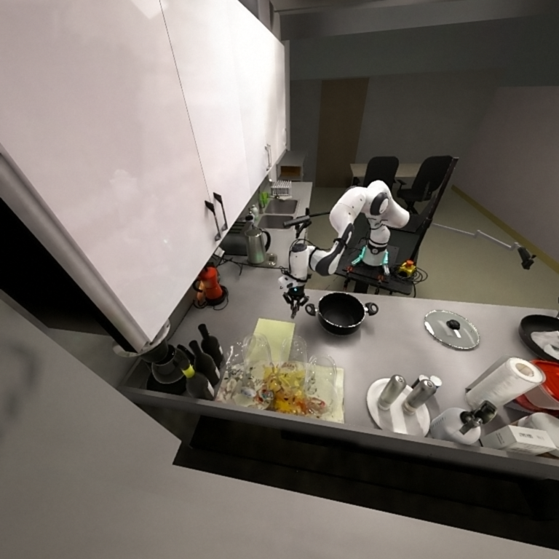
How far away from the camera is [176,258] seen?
66.2 centimetres

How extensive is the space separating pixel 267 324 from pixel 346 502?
120.5cm

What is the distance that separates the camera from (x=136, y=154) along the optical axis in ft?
1.610

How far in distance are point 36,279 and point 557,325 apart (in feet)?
6.803

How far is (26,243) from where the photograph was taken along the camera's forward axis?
0.347 meters

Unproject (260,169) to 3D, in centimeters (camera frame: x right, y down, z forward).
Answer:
(-13.1, -77.9, 152.4)

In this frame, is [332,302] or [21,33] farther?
[332,302]

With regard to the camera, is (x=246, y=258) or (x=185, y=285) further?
(x=246, y=258)

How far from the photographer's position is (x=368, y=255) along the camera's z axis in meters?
1.452

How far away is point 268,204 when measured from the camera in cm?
252.6

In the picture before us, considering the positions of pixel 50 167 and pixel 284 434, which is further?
pixel 284 434

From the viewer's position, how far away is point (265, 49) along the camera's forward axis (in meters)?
1.406

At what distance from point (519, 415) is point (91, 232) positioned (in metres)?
1.489

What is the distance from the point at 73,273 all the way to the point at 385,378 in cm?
111.9

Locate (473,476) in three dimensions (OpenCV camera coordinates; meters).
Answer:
(1.186, 1.204, 1.318)

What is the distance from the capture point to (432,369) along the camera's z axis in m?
0.986

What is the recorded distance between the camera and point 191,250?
2.434 ft

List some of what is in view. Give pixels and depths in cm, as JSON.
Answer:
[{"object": "red moka pot", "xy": [212, 287], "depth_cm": 127.1}, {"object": "white paper towel roll", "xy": [493, 385], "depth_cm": 75.8}, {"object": "cabinet door", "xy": [223, 166], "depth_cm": 93.1}, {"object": "white sea salt box", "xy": [504, 438], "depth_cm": 68.5}, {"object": "dark wine bottle", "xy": [199, 387], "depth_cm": 81.1}, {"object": "spray bottle", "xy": [447, 427], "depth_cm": 72.2}]
